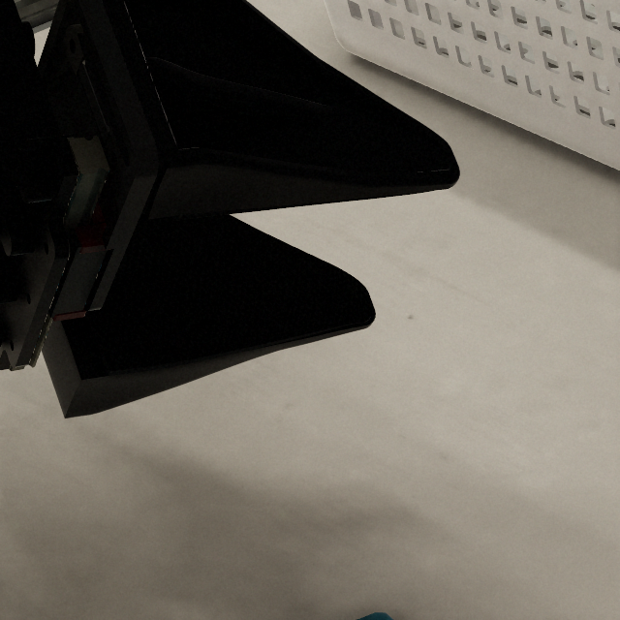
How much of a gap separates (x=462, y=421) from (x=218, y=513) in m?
0.075

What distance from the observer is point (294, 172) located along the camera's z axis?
472 millimetres

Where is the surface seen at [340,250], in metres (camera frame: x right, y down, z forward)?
(0.009, -0.018, 0.682)

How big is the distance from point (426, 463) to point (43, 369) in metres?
0.120

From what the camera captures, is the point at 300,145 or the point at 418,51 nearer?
the point at 300,145

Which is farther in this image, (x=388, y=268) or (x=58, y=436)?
(x=388, y=268)

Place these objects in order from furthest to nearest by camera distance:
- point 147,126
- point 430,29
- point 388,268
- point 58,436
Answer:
point 430,29 > point 388,268 > point 58,436 > point 147,126

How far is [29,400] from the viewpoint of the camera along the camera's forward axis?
24.55 inches

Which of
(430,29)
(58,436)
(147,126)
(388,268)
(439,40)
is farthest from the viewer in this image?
(439,40)

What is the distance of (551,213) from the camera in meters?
0.694

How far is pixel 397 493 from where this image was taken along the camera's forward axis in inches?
22.82

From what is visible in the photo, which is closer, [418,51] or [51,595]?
[51,595]

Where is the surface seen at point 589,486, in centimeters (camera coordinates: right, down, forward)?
(7.3, 4.6, 57.8)

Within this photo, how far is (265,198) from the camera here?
0.476 meters

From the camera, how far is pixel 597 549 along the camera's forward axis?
557 millimetres

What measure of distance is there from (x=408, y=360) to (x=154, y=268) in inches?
4.47

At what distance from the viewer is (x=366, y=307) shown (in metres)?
0.552

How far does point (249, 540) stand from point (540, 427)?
0.089 meters

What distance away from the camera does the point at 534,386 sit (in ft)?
2.024

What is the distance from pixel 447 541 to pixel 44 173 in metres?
0.161

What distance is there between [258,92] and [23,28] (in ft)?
0.173

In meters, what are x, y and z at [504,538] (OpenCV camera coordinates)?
(0.049, 0.058, 0.562)

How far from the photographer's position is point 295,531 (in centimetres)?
56.9
